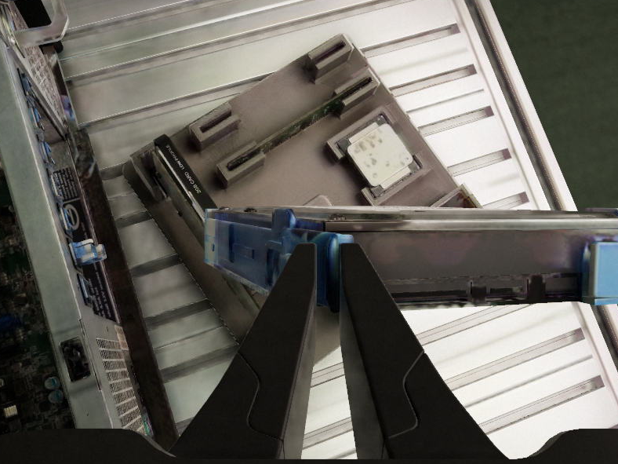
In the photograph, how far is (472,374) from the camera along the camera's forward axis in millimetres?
544

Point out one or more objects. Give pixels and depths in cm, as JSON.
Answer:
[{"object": "graphics card", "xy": [191, 198], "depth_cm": 44.4}, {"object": "silver cpu chip", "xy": [395, 162], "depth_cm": 53.2}]

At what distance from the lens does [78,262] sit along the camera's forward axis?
361 millimetres

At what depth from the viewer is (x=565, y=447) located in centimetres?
3.1

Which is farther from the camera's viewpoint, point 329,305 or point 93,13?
point 93,13

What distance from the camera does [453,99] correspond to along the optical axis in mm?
574

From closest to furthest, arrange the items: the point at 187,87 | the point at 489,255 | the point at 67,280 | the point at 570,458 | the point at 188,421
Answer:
the point at 570,458 → the point at 489,255 → the point at 67,280 → the point at 188,421 → the point at 187,87

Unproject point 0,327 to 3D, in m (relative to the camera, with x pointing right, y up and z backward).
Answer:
(-0.209, -0.065, -0.459)

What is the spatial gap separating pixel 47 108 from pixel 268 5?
0.21 m

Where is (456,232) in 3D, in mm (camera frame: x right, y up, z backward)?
(36, 0, -163)

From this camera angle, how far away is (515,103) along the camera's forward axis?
1.913 ft

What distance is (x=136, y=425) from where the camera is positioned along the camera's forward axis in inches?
16.16

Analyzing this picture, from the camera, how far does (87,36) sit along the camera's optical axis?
1.774ft

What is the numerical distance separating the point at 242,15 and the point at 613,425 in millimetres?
450

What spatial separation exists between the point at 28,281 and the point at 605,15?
5.020ft

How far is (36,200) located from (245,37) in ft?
0.94

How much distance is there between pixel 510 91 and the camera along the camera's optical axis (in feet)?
1.92

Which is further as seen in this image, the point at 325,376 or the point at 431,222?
the point at 325,376
